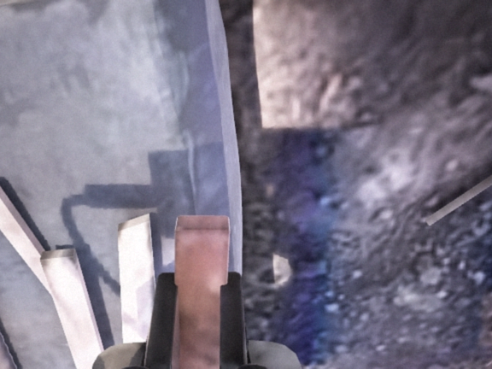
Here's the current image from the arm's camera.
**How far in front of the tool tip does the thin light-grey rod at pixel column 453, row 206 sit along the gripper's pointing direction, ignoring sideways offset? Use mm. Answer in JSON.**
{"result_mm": 156}

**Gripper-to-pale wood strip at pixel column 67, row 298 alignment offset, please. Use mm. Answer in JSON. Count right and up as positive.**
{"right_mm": -53, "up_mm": -33}

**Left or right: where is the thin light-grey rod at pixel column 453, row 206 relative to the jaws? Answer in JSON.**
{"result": "right"}

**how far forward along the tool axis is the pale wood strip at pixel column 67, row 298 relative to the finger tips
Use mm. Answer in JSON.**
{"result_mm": 38}

